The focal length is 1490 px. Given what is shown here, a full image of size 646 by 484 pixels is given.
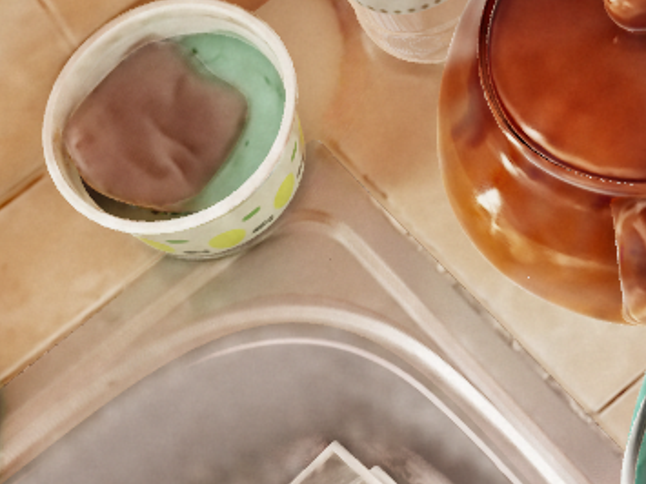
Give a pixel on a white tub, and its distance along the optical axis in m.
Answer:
[268,66], 0.764 m

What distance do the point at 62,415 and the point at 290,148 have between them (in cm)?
17.8

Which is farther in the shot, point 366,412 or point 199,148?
point 366,412

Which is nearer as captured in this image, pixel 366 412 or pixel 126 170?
pixel 126 170

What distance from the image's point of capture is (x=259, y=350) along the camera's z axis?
772 mm

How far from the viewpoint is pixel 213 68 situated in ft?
2.557

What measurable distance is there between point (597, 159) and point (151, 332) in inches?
10.57

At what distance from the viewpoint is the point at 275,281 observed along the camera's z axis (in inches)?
30.00

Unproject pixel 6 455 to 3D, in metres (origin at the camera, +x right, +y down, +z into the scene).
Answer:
(-0.158, 0.107, 0.758)

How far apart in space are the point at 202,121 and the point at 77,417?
0.537 ft

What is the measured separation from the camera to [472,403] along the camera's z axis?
71.6 cm

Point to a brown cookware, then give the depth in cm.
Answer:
(625, 91), 60.9 cm

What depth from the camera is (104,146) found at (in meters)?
0.754

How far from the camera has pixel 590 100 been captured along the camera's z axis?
61.4 cm

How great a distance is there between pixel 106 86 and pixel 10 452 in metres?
0.192

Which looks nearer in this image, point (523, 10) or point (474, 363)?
point (523, 10)

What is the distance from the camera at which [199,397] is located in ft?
2.599

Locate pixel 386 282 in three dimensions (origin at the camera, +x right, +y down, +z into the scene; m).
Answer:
(0.032, 0.021, 0.746)

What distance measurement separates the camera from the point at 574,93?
0.618m
